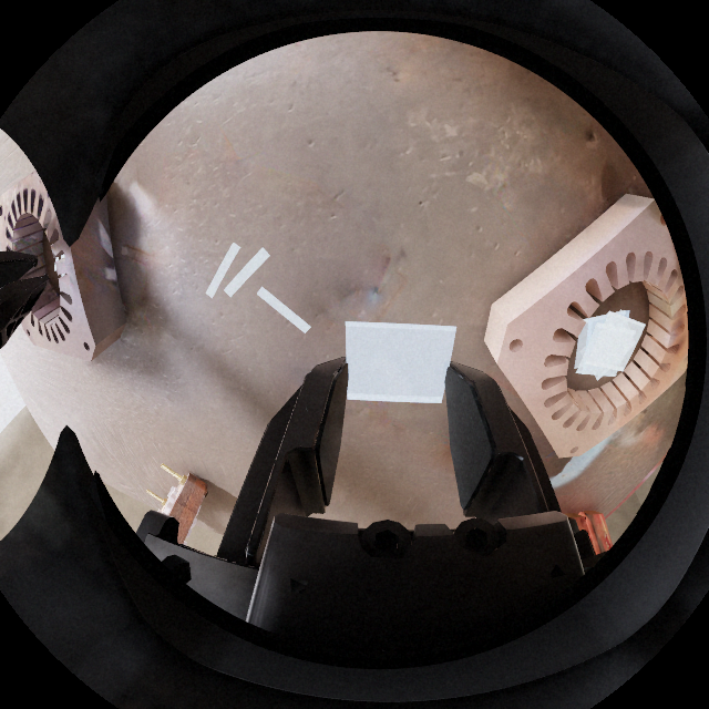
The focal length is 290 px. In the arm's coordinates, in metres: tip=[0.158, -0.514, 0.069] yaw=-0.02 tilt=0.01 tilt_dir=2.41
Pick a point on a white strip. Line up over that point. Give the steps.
White strip: at (281, 310)
Going straight down, the gripper lands at: (394, 319)
Error right in the image ≈ -0.055 m
Error up in the image ≈ 0.004 m
Image right, in the arm's axes = (cos(yaw), sin(yaw)) = (cos(-0.02), sin(-0.02)) = (1.000, -0.020)
Image up, in the arm's axes = (-sin(yaw), cos(yaw)) = (0.020, 1.000)
Move = error right × image right + error up × image up = -0.055 × (1.000, -0.020) + 0.004 × (0.020, 1.000) = (-0.055, 0.005) m
Goal = tip + move = (0.158, -0.514) + (-0.055, 0.005) = (0.103, -0.509) m
Distance to move = √((-0.055)² + 0.005²) = 0.055 m
Already lined up (within 0.02 m)? 0.055 ≥ 0.02, so no
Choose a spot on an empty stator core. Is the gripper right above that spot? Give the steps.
Empty stator core: at (624, 243)
Going straight down, the gripper lands at: (394, 319)
Error right in the image ≈ 0.102 m
Error up in the image ≈ 0.056 m
Image right, in the arm's axes = (cos(yaw), sin(yaw)) = (cos(-0.02), sin(-0.02)) = (1.000, -0.020)
Image up, in the arm's axes = (-sin(yaw), cos(yaw)) = (0.020, 1.000)
Move = error right × image right + error up × image up = 0.102 × (1.000, -0.020) + 0.056 × (0.020, 1.000) = (0.103, 0.054) m
Goal = tip + move = (0.158, -0.514) + (0.103, 0.054) = (0.261, -0.460) m
Distance to move = √(0.103² + 0.054²) = 0.116 m
Lined up (within 0.02 m)? 0.116 ≥ 0.02, so no
